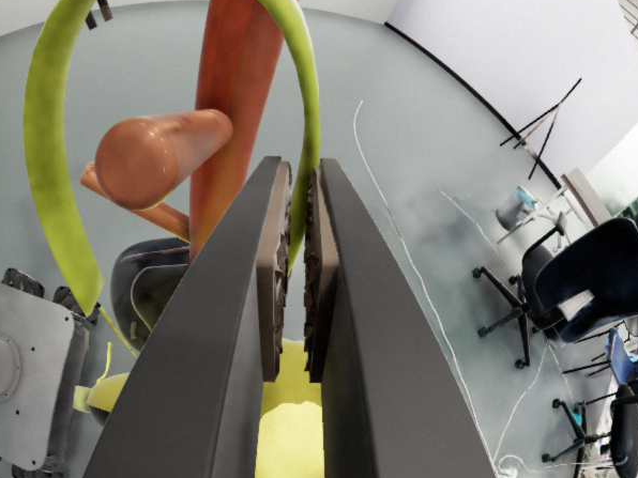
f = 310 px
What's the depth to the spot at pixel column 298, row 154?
The spot at pixel column 298, row 154 sits about 173.9 cm away.
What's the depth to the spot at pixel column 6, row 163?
The spot at pixel column 6, row 163 sits about 103.5 cm away.
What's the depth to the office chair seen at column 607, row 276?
The office chair seen at column 607, row 276 sits about 88.6 cm away.
